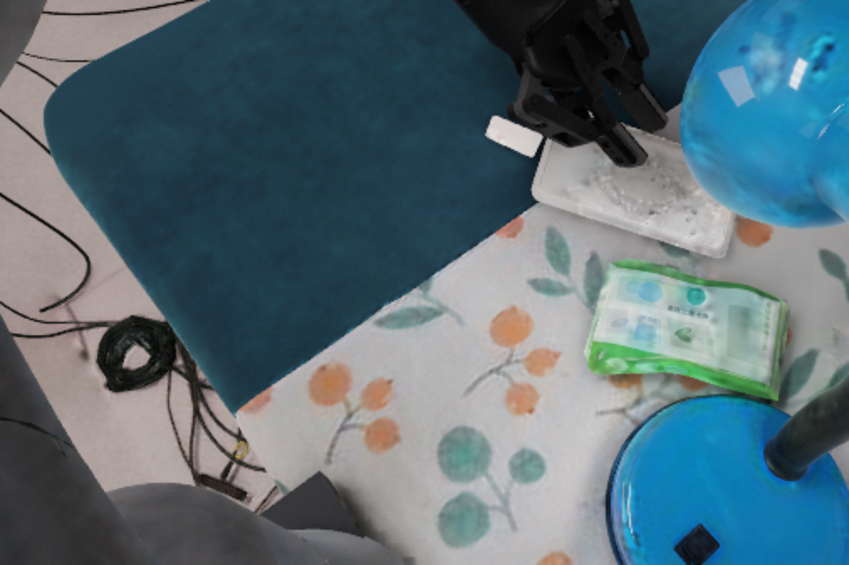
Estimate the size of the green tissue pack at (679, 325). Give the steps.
Physical span ≈ 12.5 cm
Edges: (595, 313), (785, 341)
Span in the image = sqrt((785 - 595)^2 + (341 - 313)^2) = 192 px
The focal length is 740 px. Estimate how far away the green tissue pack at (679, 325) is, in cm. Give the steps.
Distance = focal length * physical span / span in the image = 740 * 12.5 / 192 = 48.2 cm
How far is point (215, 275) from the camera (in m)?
0.527
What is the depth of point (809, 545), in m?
0.418
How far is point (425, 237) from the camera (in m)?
0.543
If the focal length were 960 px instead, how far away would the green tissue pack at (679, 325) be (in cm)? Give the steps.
Distance = focal length * physical span / span in the image = 960 * 12.5 / 192 = 62.5 cm
